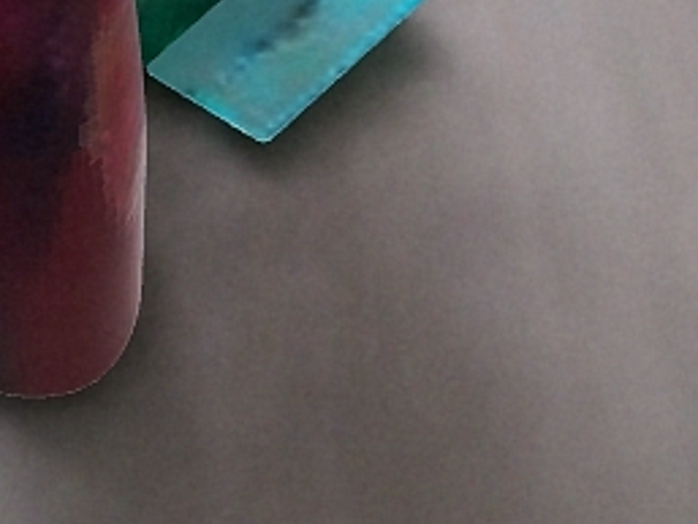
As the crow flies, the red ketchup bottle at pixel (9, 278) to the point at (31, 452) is 55 mm.
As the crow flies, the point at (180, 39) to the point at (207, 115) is 27 mm.
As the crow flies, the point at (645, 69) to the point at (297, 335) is 159 mm.
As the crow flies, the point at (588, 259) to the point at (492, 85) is 70 mm.
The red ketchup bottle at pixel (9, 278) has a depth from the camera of 293 mm.
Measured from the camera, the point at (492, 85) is 428 mm away.
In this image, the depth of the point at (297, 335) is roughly 360 mm.
